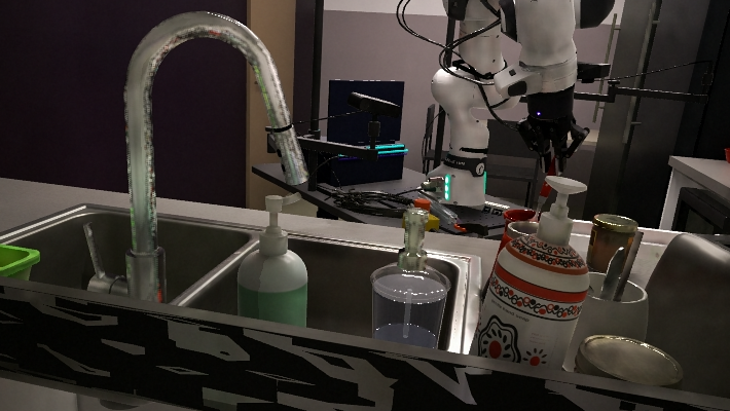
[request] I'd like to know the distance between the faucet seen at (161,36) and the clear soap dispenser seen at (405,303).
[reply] around 15.5 in
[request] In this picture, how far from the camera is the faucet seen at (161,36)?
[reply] around 24.1 in
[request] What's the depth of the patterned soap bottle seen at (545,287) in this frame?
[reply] around 19.1 in
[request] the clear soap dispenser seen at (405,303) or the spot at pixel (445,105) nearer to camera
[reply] the clear soap dispenser seen at (405,303)
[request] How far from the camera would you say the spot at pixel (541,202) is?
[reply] around 40.4 in
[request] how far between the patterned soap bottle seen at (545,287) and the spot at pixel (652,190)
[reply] around 96.7 in
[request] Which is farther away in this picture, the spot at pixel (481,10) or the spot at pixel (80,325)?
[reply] the spot at pixel (481,10)
